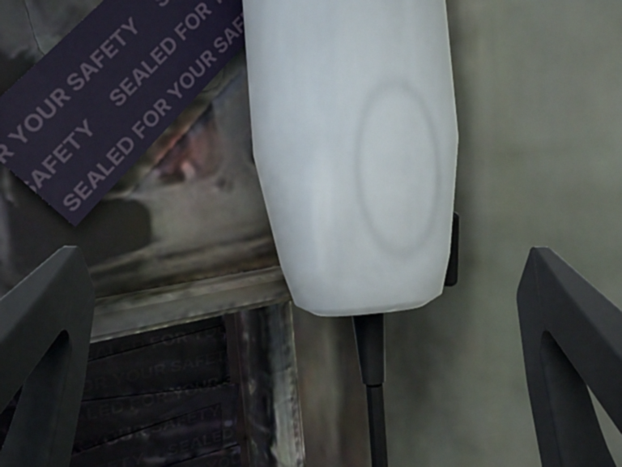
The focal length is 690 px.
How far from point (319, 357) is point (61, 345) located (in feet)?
0.64

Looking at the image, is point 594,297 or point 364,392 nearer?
point 594,297

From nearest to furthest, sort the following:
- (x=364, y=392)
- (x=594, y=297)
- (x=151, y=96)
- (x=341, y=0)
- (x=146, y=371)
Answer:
(x=594, y=297), (x=341, y=0), (x=151, y=96), (x=146, y=371), (x=364, y=392)

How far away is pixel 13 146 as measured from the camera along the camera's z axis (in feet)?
0.58

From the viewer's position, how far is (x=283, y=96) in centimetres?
17.8

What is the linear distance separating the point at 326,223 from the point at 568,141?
6.9 centimetres

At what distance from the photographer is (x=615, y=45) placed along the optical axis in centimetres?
17.2

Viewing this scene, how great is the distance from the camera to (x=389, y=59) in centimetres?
17.6

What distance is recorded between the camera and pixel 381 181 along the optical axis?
17.8 cm

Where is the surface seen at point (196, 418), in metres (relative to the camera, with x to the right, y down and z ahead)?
(-0.044, 0.071, 0.263)

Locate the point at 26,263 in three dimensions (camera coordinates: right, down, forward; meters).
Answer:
(-0.076, 0.008, 0.183)

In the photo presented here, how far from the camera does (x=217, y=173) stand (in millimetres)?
211

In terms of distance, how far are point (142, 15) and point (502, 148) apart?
111 mm

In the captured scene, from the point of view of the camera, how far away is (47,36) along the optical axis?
18.2 centimetres

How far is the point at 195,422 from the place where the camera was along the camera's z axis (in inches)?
10.36

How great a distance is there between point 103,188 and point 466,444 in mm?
142

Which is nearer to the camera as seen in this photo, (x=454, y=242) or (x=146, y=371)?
(x=454, y=242)
